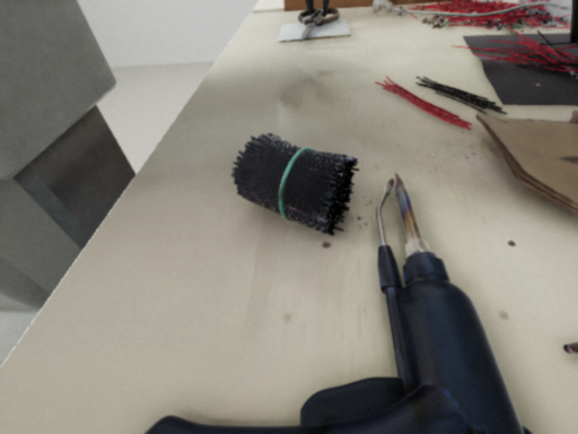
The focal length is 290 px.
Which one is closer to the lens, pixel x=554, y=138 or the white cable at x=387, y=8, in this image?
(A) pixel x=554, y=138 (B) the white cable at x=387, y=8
A

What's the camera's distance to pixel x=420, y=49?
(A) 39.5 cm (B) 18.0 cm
A

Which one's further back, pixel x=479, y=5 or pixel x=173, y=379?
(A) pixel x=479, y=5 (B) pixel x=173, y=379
A

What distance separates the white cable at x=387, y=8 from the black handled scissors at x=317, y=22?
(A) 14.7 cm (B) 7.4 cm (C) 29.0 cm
A

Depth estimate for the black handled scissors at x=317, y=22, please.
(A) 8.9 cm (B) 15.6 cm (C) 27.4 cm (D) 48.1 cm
D

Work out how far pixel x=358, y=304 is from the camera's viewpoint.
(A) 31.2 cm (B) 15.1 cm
B

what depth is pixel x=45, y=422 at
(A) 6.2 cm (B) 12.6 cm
B

